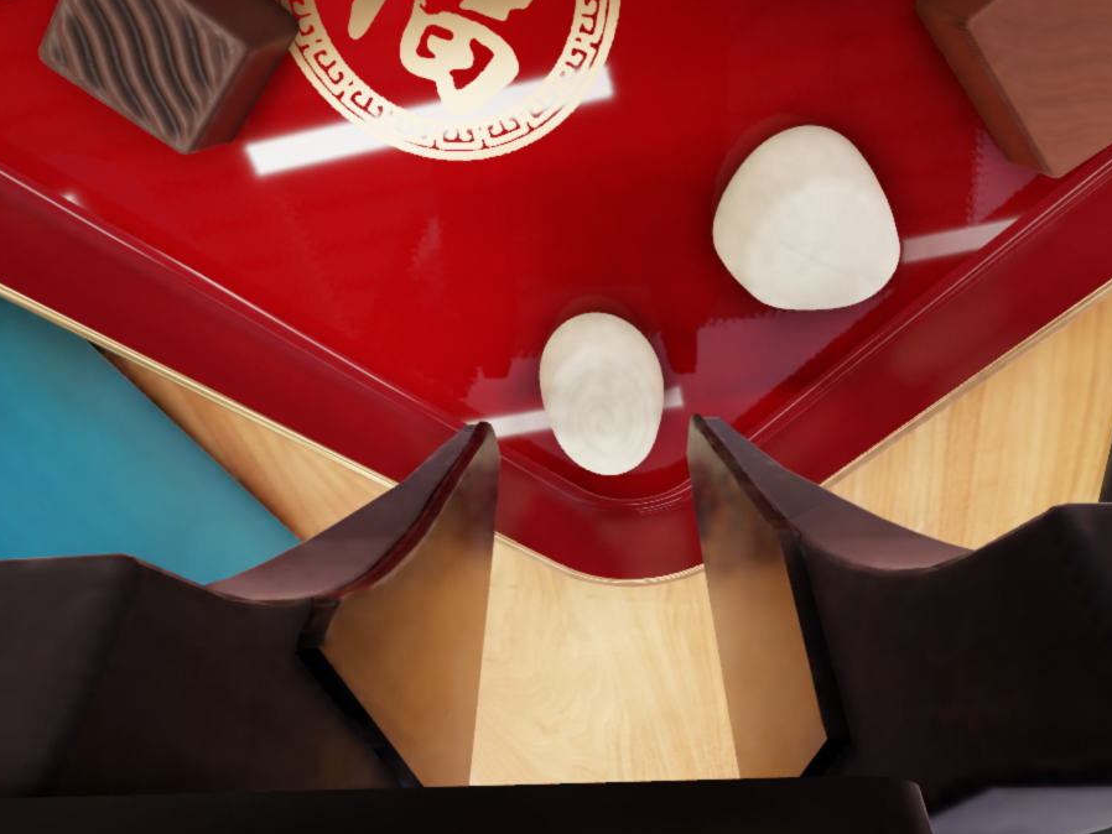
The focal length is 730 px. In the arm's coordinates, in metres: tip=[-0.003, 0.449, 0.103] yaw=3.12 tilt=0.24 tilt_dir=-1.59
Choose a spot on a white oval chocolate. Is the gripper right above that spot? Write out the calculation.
White oval chocolate: at (624, 385)
Going straight down, the gripper lands at: (587, 399)
Gap right in the picture ≈ 0.008 m
Gap up in the picture ≈ 0.003 m
Picture right, in the arm's axes = (cos(yaw), sin(yaw)) = (cos(3.12), sin(3.12)) = (-1.000, 0.022)
Picture up, in the arm's axes = (-sin(yaw), cos(yaw)) = (-0.022, -1.000)
Move = gap right * picture right + gap up * picture up = 0.008 * (-1.000, 0.022) + 0.003 * (-0.022, -1.000) = (-0.008, -0.003) m
New position = tip + move = (-0.003, 0.449) + (-0.008, -0.003) = (-0.011, 0.446) m
Length of the move = sqrt((-0.008)^2 + (-0.003)^2) = 0.009 m
Lined up (within 0.02 m)? 0.009 < 0.02, so yes
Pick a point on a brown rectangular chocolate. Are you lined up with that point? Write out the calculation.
Brown rectangular chocolate: at (1034, 14)
Going straight down, the gripper lands at: (587, 399)
Gap right in the picture ≈ 0.066 m
Gap up in the picture ≈ 0.071 m
Picture right, in the arm's axes = (cos(yaw), sin(yaw)) = (cos(3.12), sin(3.12)) = (-1.000, 0.022)
Picture up, in the arm's axes = (-sin(yaw), cos(yaw)) = (-0.022, -1.000)
Move = gap right * picture right + gap up * picture up = 0.066 * (-1.000, 0.022) + 0.071 * (-0.022, -1.000) = (-0.068, -0.070) m
New position = tip + move = (-0.003, 0.449) + (-0.068, -0.070) = (-0.071, 0.379) m
Length of the move = sqrt((-0.068)^2 + (-0.070)^2) = 0.098 m
Lined up (within 0.02 m)? 0.098 >= 0.02, so no
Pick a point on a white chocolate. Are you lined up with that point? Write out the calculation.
White chocolate: at (779, 238)
Going straight down, the gripper lands at: (587, 399)
Gap right in the picture ≈ 0.033 m
Gap up in the picture ≈ 0.039 m
Picture right, in the arm's axes = (cos(yaw), sin(yaw)) = (cos(3.12), sin(3.12)) = (-1.000, 0.022)
Picture up, in the arm's axes = (-sin(yaw), cos(yaw)) = (-0.022, -1.000)
Move = gap right * picture right + gap up * picture up = 0.033 * (-1.000, 0.022) + 0.039 * (-0.022, -1.000) = (-0.034, -0.038) m
New position = tip + move = (-0.003, 0.449) + (-0.034, -0.038) = (-0.037, 0.411) m
Length of the move = sqrt((-0.034)^2 + (-0.038)^2) = 0.051 m
Lined up (within 0.02 m)? 0.051 >= 0.02, so no
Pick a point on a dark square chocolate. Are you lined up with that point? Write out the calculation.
Dark square chocolate: at (192, 17)
Going straight down, the gripper lands at: (587, 399)
Gap right in the picture ≈ -0.055 m
Gap up in the picture ≈ 0.075 m
Picture right, in the arm's axes = (cos(yaw), sin(yaw)) = (cos(3.12), sin(3.12)) = (-1.000, 0.022)
Picture up, in the arm's axes = (-sin(yaw), cos(yaw)) = (-0.022, -1.000)
Move = gap right * picture right + gap up * picture up = -0.055 * (-1.000, 0.022) + 0.075 * (-0.022, -1.000) = (0.053, -0.076) m
New position = tip + move = (-0.003, 0.449) + (0.053, -0.076) = (0.050, 0.373) m
Length of the move = sqrt(0.053^2 + (-0.076)^2) = 0.093 m
Lined up (within 0.02 m)? 0.093 >= 0.02, so no
